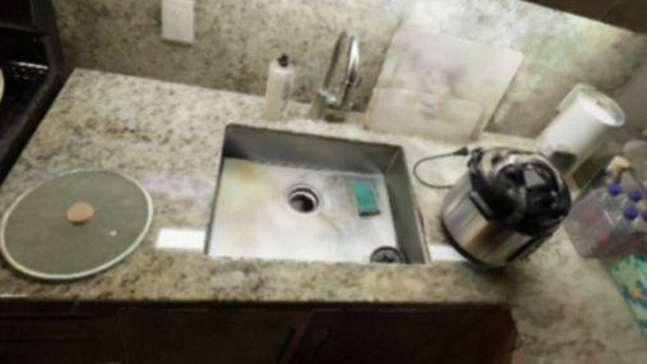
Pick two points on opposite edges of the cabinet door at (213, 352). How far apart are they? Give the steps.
True size ≈ 39.9 cm
Opposite edges: (127, 352), (292, 352)
Size in the image = 292 - 127 = 165 px
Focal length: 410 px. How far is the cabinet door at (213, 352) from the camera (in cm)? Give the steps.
Depth = focal length * true size / size in the image = 410 * 39.9 / 165 = 99.1 cm
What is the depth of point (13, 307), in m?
0.76
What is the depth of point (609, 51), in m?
1.26
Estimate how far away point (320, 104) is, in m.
1.16
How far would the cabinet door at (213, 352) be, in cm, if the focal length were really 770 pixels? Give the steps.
Depth = focal length * true size / size in the image = 770 * 39.9 / 165 = 186.2 cm
